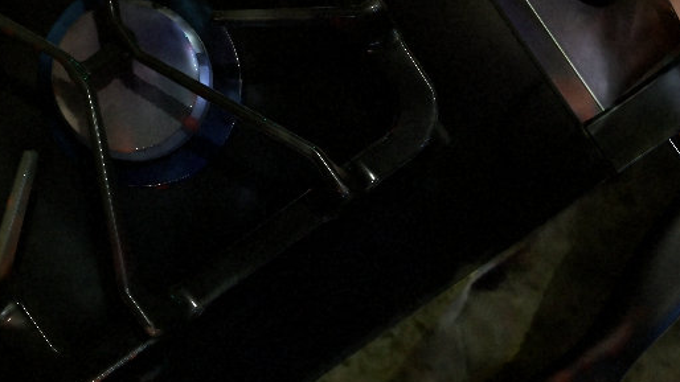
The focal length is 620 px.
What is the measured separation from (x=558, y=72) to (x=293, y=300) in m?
0.175

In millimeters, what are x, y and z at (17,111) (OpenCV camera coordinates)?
(-165, -41, 313)

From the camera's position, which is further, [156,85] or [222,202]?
[222,202]

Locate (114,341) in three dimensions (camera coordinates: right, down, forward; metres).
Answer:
(-0.107, 0.071, 0.288)

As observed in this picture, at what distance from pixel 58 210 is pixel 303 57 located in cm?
14.8

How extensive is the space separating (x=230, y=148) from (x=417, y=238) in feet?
0.345

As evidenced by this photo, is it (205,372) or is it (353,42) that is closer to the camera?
(353,42)

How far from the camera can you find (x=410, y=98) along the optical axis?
0.939ft

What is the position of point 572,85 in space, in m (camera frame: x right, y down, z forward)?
(0.114, -0.052, 0.309)

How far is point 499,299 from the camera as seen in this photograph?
31.8 cm

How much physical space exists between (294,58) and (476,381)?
189 mm

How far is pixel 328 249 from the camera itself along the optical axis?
315mm

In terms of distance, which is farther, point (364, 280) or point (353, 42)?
point (364, 280)

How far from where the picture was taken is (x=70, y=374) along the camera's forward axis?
28.9 cm

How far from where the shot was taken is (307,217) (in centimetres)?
28.7

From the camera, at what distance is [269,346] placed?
0.317 m

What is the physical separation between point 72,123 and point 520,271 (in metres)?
0.231

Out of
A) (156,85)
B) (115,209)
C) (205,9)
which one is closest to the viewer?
(115,209)

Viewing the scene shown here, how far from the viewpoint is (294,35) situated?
1.026ft

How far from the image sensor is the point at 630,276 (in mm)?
264

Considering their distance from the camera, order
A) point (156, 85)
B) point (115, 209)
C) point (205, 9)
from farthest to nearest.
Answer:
1. point (205, 9)
2. point (156, 85)
3. point (115, 209)

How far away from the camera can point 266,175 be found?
12.38 inches

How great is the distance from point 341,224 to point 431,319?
6.7 cm
